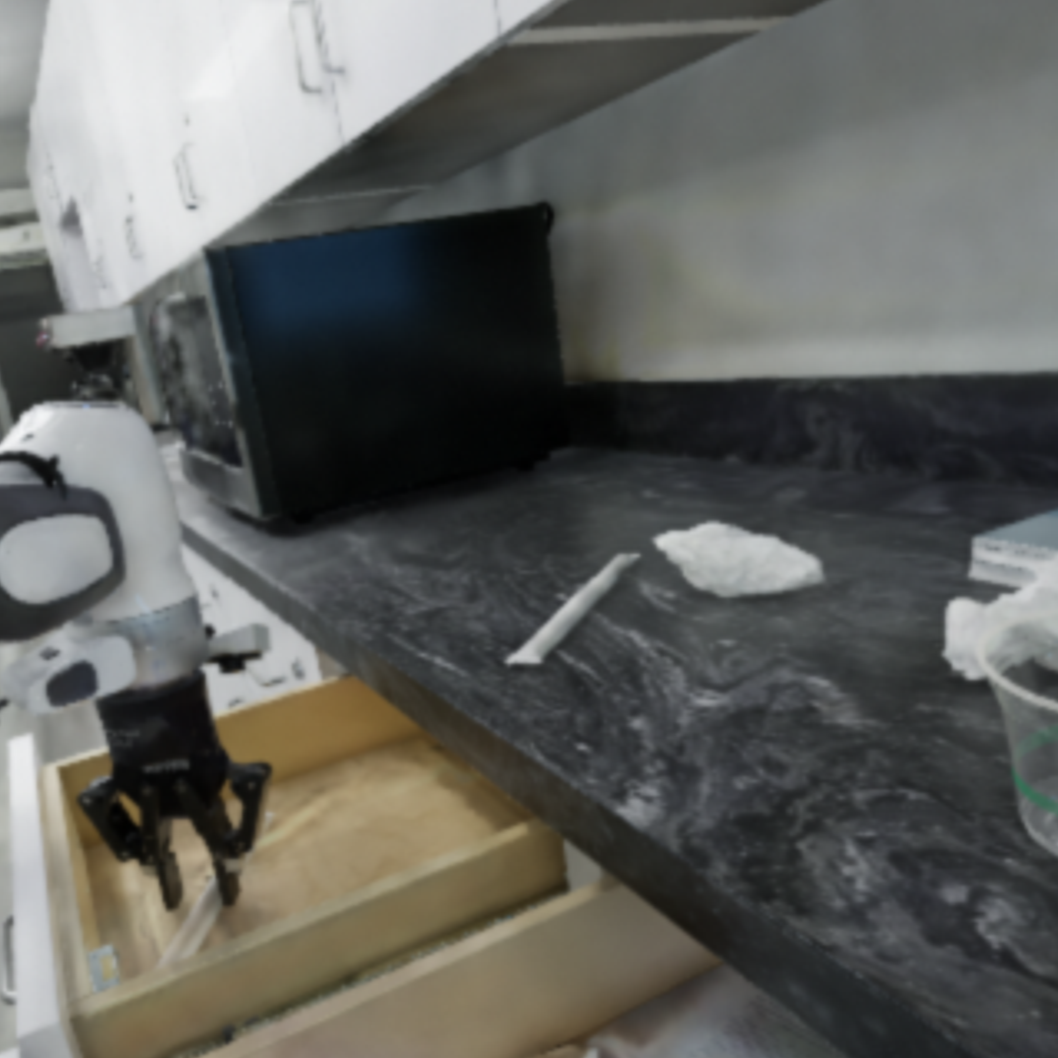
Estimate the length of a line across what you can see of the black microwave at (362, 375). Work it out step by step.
Real span ≈ 33.7 cm
Opposite edges: (343, 228), (379, 500)
Apparent span = √((379 − 343)² + (500 − 228)²) = 274 px
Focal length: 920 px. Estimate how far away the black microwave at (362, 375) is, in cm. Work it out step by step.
Distance from the camera = focal length × real span ÷ apparent span = 920 × 33.7 ÷ 274 = 113.2 cm
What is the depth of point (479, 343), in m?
1.204
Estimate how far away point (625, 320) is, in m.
1.285
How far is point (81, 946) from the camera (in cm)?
51.3
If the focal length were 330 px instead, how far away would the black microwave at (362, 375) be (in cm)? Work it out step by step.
Distance from the camera = focal length × real span ÷ apparent span = 330 × 33.7 ÷ 274 = 40.6 cm
